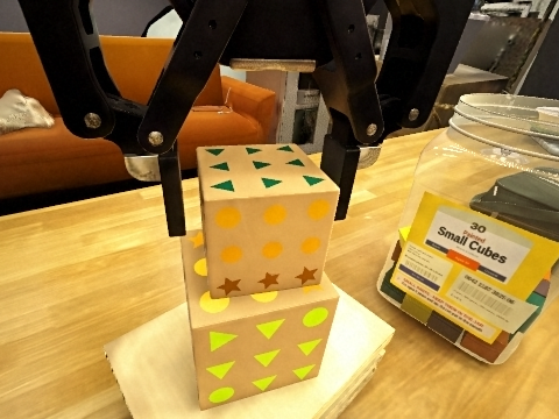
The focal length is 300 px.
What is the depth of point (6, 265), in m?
0.32
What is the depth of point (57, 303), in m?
0.28
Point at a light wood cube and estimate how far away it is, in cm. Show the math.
Position in the image: (250, 340)
Edge pixels: (188, 321), (337, 303)
Size in pixels = √((337 - 188)² + (321 - 303)²) = 150 px
Real size ≈ 6.9 cm
Depth = focal length × real size / size in pixels = 300 × 6.9 / 150 = 13.8 cm
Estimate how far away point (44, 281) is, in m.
0.31
